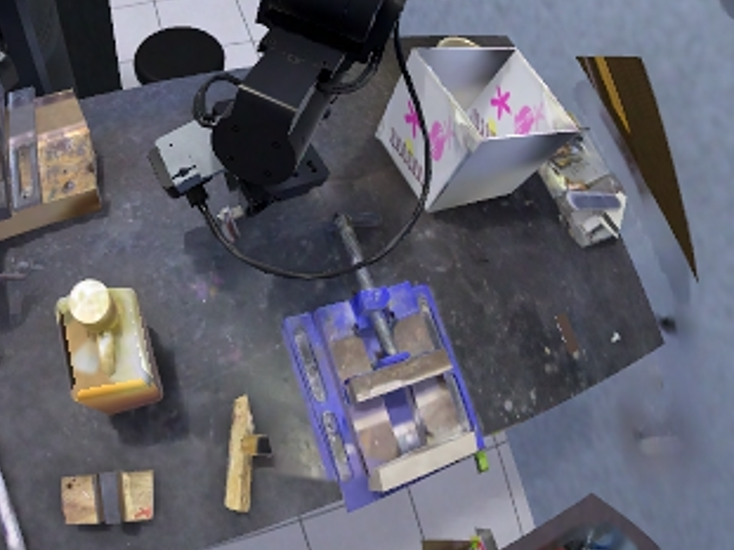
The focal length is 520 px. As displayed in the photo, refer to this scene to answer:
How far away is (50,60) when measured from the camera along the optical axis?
1054 mm

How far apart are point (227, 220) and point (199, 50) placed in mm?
753

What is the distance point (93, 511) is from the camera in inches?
14.15

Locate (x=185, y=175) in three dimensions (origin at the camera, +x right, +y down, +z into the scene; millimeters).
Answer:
(-132, -75, 365)

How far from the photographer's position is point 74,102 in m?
0.472

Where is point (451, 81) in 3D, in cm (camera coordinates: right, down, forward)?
(9.9, -21.6, 55.7)

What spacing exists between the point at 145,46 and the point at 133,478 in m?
0.989

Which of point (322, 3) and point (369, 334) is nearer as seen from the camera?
point (322, 3)

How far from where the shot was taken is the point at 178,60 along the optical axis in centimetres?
103.8

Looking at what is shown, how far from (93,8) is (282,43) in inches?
34.54

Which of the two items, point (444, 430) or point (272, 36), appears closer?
point (272, 36)

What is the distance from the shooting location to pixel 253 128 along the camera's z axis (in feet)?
0.954

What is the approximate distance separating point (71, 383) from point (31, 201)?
0.671ft

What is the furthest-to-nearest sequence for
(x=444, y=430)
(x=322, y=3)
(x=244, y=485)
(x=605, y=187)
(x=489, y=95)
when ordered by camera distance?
1. (x=605, y=187)
2. (x=489, y=95)
3. (x=444, y=430)
4. (x=244, y=485)
5. (x=322, y=3)

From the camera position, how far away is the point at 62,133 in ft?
1.495

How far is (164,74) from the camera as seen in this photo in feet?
3.329

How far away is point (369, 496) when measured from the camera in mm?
458
